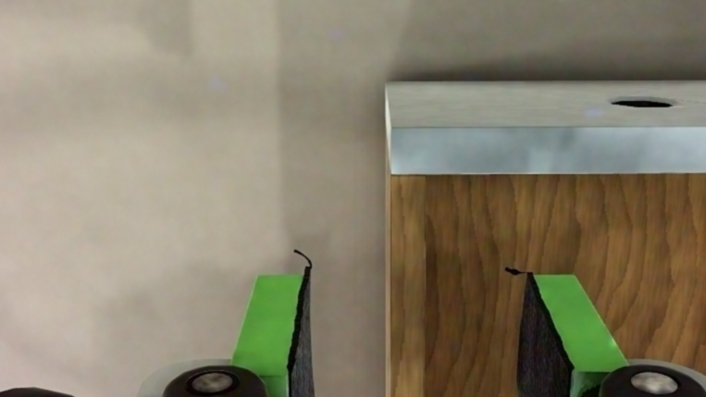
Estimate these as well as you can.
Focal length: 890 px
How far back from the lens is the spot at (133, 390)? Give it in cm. 21.6 centimeters
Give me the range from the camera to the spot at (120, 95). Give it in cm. 19.7 centimeters
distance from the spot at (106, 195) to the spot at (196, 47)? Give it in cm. 4.0 centimeters
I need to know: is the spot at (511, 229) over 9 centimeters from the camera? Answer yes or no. yes
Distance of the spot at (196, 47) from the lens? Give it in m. 0.193 meters
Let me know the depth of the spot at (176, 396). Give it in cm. 9.7 centimeters
